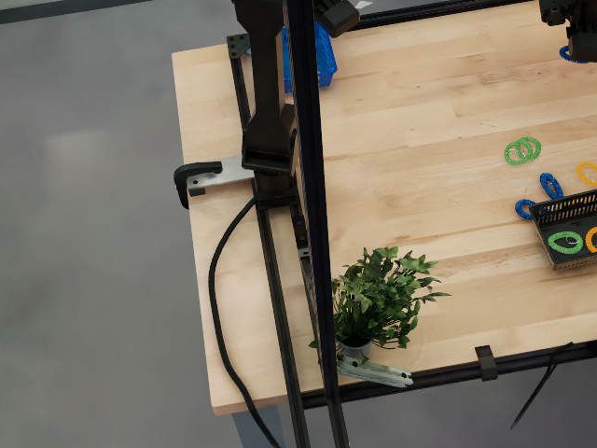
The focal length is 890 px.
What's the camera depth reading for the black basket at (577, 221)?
1.46 metres

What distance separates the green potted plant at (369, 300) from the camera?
1.19 metres

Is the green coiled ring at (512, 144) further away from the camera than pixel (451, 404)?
No

